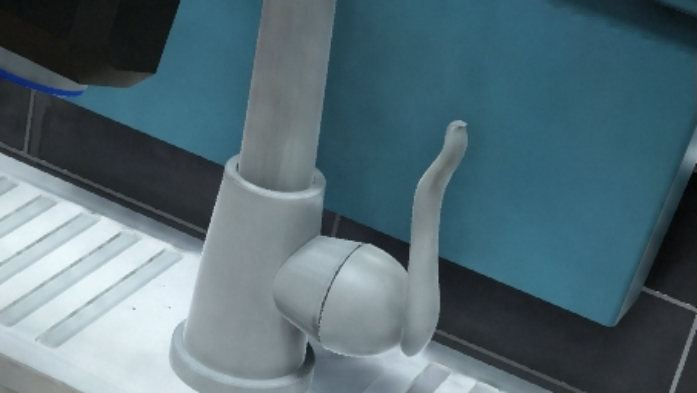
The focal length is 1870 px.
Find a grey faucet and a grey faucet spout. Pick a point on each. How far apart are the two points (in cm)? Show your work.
Grey faucet: at (246, 352), depth ≈ 60.9 cm
Grey faucet spout: at (291, 153), depth ≈ 58.3 cm
Difference in the image plane ≈ 6.4 cm
Depth difference = 60.9 − 58.3 = 2.6 cm
Distance = √(difference in the image plane² + depth difference²) = √(6.4² + 2.6²) = 6.9 cm
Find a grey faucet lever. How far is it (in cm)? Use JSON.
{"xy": [368, 318], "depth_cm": 58.4}
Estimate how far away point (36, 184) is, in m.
0.716
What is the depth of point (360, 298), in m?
0.583
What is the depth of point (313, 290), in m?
0.589
